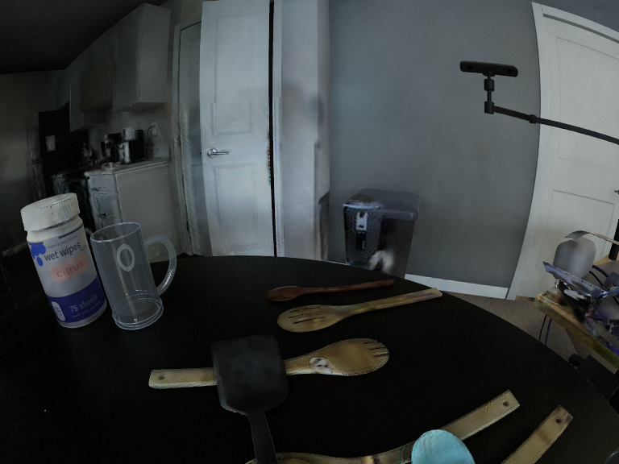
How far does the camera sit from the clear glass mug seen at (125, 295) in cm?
33.3 cm
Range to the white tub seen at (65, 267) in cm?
30.2 cm
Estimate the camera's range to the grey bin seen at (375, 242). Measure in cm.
141.7 cm
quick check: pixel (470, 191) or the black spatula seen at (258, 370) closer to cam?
the black spatula seen at (258, 370)
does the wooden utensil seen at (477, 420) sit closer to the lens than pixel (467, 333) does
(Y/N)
Y
